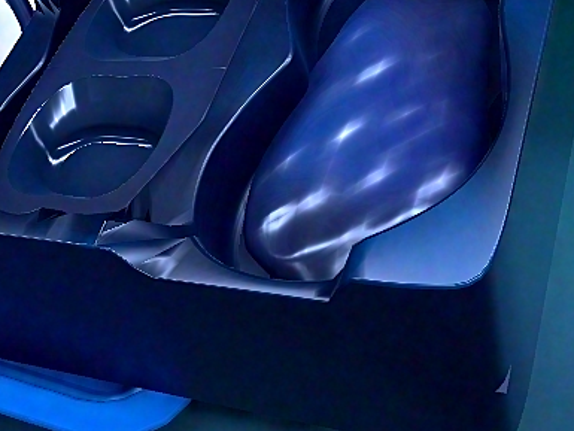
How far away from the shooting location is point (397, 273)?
21.2 centimetres

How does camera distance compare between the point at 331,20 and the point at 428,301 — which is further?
the point at 331,20

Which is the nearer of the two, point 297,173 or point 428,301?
point 428,301

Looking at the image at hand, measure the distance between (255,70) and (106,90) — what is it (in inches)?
2.54

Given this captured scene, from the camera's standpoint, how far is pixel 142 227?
0.822 feet

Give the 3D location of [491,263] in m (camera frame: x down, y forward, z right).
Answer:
(0.010, 0.208, 0.045)

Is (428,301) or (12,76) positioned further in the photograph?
(12,76)

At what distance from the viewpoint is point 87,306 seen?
274 mm

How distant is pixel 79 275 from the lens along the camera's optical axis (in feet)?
0.849

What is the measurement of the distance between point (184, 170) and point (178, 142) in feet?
0.065

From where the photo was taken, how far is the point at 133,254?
24.6cm

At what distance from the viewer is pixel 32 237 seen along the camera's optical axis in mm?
252

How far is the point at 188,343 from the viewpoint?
0.891ft

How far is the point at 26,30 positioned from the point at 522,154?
0.221 metres

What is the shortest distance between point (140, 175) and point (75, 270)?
0.049 meters

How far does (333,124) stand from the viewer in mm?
296

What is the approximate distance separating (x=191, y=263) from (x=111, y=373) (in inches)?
3.25

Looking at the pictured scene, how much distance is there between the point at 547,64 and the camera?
0.251 metres

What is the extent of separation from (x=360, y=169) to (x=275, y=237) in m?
0.033

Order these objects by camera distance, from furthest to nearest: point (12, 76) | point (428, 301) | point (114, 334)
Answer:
1. point (12, 76)
2. point (114, 334)
3. point (428, 301)

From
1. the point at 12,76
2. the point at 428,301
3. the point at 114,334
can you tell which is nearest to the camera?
the point at 428,301

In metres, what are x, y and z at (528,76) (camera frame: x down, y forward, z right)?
(-0.035, 0.237, 0.061)

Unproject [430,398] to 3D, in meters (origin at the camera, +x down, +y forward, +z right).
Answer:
(0.048, 0.248, 0.037)
